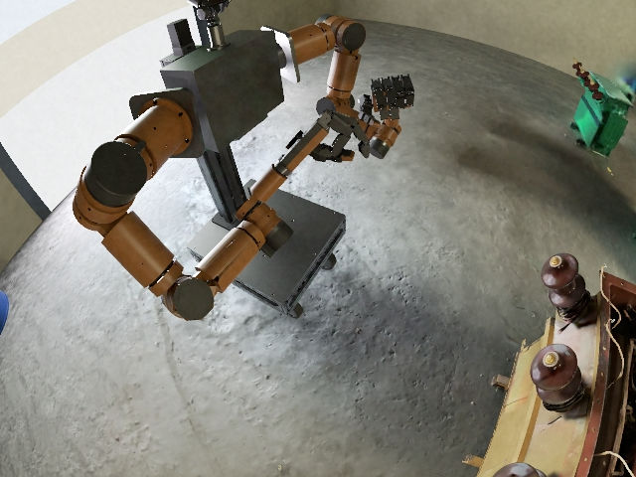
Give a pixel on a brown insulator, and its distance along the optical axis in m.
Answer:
(556, 279), 0.732 m

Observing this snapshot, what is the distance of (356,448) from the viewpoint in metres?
1.181

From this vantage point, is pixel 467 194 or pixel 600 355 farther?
pixel 467 194

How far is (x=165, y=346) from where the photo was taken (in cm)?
153.4

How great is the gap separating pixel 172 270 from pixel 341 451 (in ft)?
3.702

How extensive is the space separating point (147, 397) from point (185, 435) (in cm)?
31.1

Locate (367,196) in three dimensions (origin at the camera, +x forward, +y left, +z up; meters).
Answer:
(2.123, -0.340, 0.292)

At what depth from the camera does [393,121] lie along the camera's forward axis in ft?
3.304

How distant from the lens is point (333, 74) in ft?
3.525

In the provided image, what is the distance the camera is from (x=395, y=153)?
2.396 m

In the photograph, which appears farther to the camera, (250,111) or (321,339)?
(321,339)

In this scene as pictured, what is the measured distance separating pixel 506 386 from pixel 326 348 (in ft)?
3.181

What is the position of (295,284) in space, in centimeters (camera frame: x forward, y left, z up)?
(127.4, 9.2, -19.1)

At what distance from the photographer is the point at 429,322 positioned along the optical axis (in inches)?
60.39

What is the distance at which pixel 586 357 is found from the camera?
673 mm

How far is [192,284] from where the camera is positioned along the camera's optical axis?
0.631m

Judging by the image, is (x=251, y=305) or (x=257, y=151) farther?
(x=257, y=151)

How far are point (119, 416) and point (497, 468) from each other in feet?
6.089
